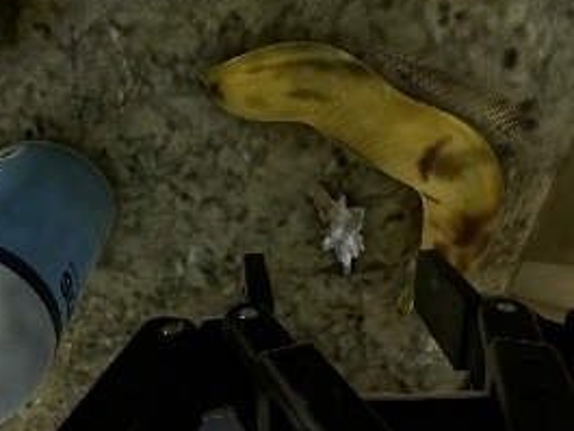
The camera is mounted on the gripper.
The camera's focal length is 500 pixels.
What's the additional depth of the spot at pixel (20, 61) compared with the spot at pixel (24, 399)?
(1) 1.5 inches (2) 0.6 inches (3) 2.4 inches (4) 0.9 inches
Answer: (3)
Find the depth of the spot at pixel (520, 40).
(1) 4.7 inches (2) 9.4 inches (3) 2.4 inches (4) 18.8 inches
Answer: (2)
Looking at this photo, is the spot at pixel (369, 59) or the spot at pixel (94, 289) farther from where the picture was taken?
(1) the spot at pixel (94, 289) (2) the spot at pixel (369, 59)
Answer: (1)
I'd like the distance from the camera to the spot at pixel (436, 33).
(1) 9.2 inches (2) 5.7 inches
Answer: (1)
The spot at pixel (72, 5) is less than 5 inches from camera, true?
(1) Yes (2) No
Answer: (2)
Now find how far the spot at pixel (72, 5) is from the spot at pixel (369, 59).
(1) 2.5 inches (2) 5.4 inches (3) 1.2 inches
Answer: (2)
